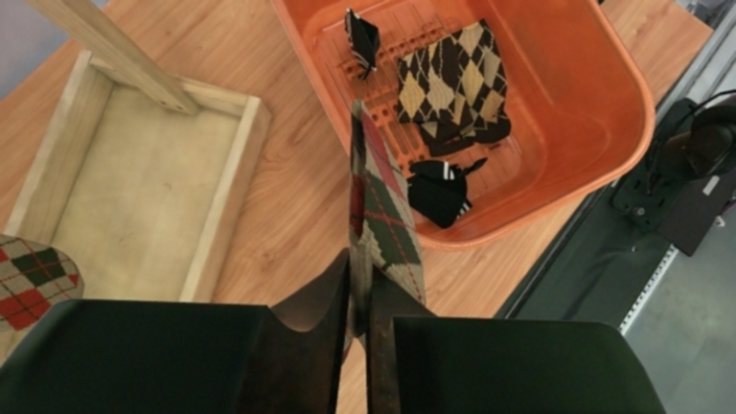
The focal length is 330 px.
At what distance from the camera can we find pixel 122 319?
1.22 inches

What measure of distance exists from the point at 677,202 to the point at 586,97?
24.3cm

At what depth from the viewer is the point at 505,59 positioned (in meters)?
0.442

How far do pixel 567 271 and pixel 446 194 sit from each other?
7.66 inches

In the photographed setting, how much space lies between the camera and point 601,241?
1.480 ft

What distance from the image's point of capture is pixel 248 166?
1.433 feet

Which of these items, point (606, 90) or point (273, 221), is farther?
point (273, 221)

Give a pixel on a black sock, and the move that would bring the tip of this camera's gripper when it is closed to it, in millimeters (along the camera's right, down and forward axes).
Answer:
(436, 190), offset (95, -39, 300)

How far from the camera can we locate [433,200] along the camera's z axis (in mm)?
443

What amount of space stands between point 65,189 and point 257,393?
1.836 ft

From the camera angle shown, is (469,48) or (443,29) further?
(443,29)

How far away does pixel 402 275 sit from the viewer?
104 millimetres

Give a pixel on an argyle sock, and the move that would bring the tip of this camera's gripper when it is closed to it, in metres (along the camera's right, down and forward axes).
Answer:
[382,233], offset (0.009, -0.009, -0.040)

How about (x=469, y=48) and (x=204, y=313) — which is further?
(x=469, y=48)

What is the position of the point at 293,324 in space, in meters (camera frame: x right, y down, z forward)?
(-0.014, 0.023, 0.064)

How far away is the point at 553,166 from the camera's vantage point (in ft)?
1.372

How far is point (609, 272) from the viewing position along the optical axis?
0.446m

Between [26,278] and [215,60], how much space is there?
34.3 cm

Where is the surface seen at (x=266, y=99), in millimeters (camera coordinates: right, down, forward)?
(-144, -154, 474)
